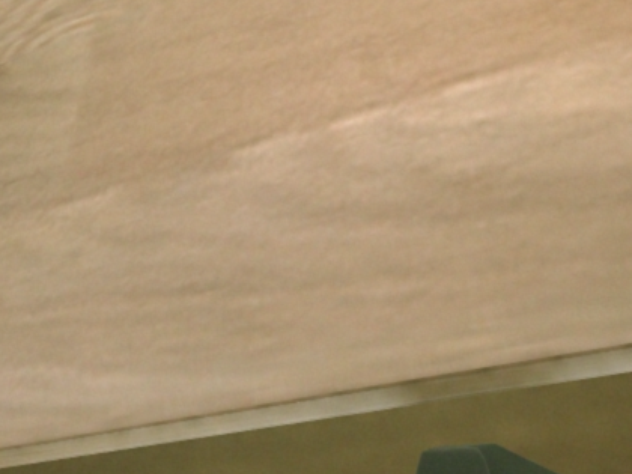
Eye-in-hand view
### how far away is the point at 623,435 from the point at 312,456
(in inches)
5.6 inches

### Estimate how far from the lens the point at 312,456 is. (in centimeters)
27.1 centimeters

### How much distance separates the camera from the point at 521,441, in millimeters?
232 millimeters

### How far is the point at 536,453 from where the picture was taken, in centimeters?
22.7 centimeters

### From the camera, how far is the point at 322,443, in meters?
0.271 meters

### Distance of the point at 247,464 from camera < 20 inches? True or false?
true

